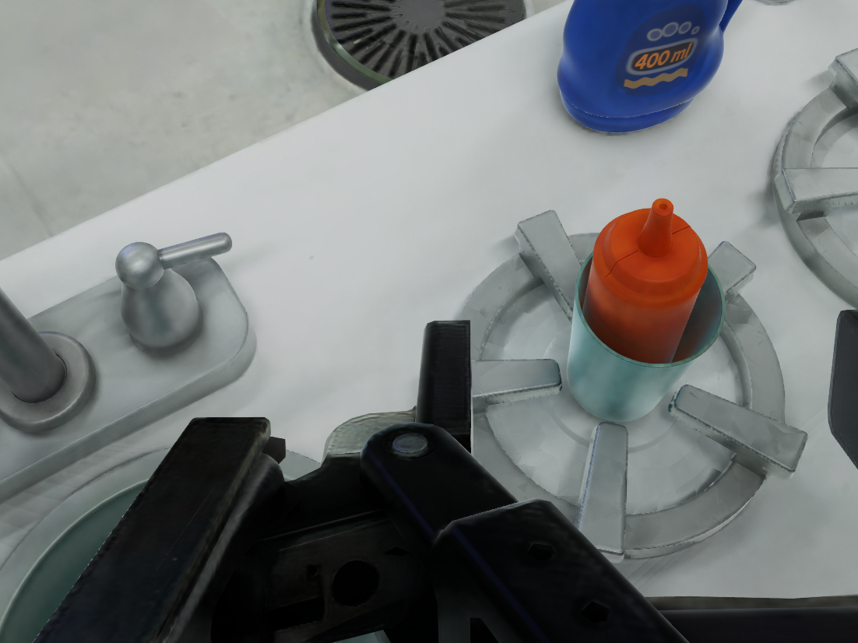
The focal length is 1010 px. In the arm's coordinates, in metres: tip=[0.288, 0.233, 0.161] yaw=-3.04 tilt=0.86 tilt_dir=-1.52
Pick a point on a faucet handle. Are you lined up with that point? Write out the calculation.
Faucet handle: at (151, 301)
Where the gripper would land if it went straight down: (523, 599)
Error right in the picture ≈ -0.132 m
Error up in the picture ≈ 0.095 m
Picture right, in the arm's axes = (cos(yaw), sin(yaw)) = (cos(-3.04), sin(-3.04)) = (-0.995, -0.101)
Picture up, in the arm's axes = (-sin(yaw), cos(yaw)) = (0.101, -0.995)
Move = error right * picture right + error up * picture up = -0.132 * (-0.995, -0.101) + 0.095 * (0.101, -0.995) = (0.141, -0.081) m
Target = tip + move = (0.288, 0.233) + (0.141, -0.081) = (0.429, 0.152) m
Length of the move = sqrt(0.141^2 + (-0.081)^2) = 0.163 m
Lined up (within 0.02 m)? 0.163 >= 0.02, so no
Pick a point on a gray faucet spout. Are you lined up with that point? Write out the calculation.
Gray faucet spout: at (33, 360)
Where the gripper would land if it went straight down: (523, 599)
Error right in the picture ≈ -0.170 m
Error up in the picture ≈ 0.073 m
Picture right, in the arm's axes = (cos(yaw), sin(yaw)) = (cos(-3.04), sin(-3.04)) = (-0.995, -0.101)
Picture up, in the arm's axes = (-sin(yaw), cos(yaw)) = (0.101, -0.995)
Move = error right * picture right + error up * picture up = -0.170 * (-0.995, -0.101) + 0.073 * (0.101, -0.995) = (0.177, -0.055) m
Target = tip + move = (0.288, 0.233) + (0.177, -0.055) = (0.465, 0.178) m
Length of the move = sqrt(0.177^2 + (-0.055)^2) = 0.185 m
Lined up (within 0.02 m)? 0.185 >= 0.02, so no
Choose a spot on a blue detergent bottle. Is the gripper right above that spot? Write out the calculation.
Blue detergent bottle: at (660, 53)
Where the gripper would land if it went straight down: (523, 599)
Error right in the picture ≈ 0.061 m
Error up in the picture ≈ 0.203 m
Picture right, in the arm's axes = (cos(yaw), sin(yaw)) = (cos(-3.04), sin(-3.04)) = (-0.995, -0.101)
Picture up, in the arm's axes = (-sin(yaw), cos(yaw)) = (0.101, -0.995)
Move = error right * picture right + error up * picture up = 0.061 * (-0.995, -0.101) + 0.203 * (0.101, -0.995) = (-0.040, -0.208) m
Target = tip + move = (0.288, 0.233) + (-0.040, -0.208) = (0.248, 0.025) m
Length of the move = sqrt((-0.040)^2 + (-0.208)^2) = 0.212 m
Lined up (within 0.02 m)? 0.212 >= 0.02, so no
